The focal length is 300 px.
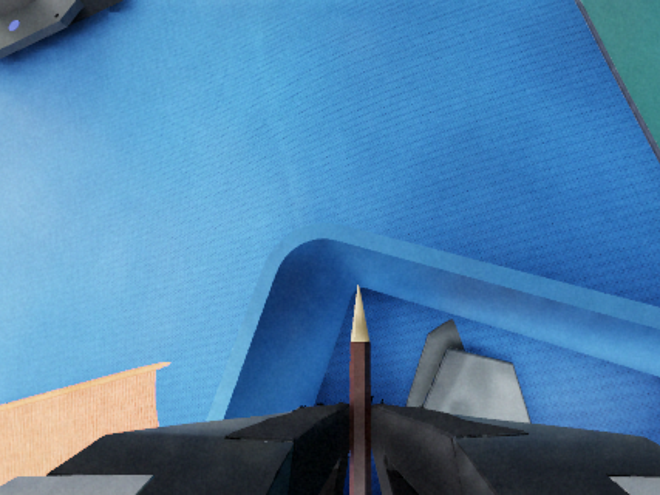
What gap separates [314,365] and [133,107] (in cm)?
23.6

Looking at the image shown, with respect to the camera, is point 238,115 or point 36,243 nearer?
point 238,115

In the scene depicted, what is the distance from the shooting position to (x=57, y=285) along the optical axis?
226 mm

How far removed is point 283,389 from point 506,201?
0.132 meters

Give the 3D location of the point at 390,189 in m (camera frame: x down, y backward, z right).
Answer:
(-0.032, -0.165, 0.034)

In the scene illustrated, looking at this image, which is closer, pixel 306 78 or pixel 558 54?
pixel 558 54

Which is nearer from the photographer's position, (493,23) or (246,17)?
(493,23)

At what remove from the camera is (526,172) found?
0.142 m

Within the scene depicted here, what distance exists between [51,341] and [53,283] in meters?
0.040

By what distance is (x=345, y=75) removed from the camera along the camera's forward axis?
0.185m

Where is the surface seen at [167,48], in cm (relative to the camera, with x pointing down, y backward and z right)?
(-15.2, -24.1, -12.3)

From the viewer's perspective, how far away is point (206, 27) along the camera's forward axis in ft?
0.765

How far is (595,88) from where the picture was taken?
138mm

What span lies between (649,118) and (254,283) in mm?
212

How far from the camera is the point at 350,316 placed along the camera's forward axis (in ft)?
0.528

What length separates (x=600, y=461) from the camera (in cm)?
3.1

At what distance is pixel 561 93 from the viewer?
0.143 metres
